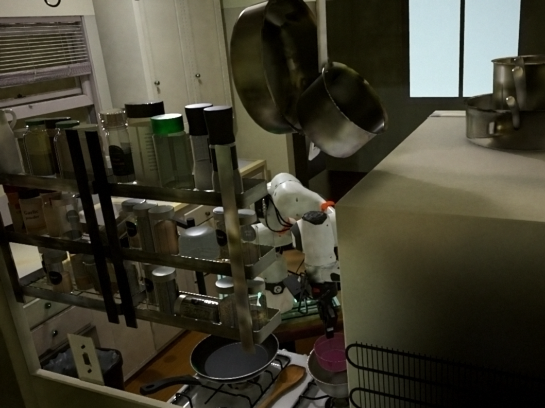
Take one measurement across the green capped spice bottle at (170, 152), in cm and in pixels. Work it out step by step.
Real size ≈ 5.3 cm
Endpoints: (155, 155), (188, 150)
Apparent size = √((188 − 155)² + (155 − 150)²) = 33 px
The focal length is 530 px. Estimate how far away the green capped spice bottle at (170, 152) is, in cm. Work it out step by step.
Depth = focal length × real size / apparent size = 530 × 5.3 / 33 = 85.1 cm
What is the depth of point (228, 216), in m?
0.848
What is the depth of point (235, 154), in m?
0.851
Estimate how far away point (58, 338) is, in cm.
256.7
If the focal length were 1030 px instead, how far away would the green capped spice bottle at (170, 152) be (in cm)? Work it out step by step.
Depth = focal length × real size / apparent size = 1030 × 5.3 / 33 = 165.4 cm
